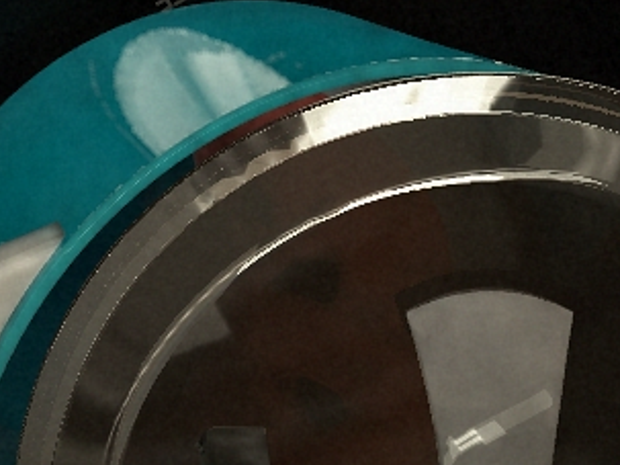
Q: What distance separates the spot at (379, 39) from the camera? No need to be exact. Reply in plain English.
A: The spot at (379, 39) sits about 8 in away.
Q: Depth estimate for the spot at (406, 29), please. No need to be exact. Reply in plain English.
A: About 10 in from the camera.
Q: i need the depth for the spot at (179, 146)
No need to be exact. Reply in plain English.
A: 7 in, roughly.
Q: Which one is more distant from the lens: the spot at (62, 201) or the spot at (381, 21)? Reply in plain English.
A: The spot at (381, 21).
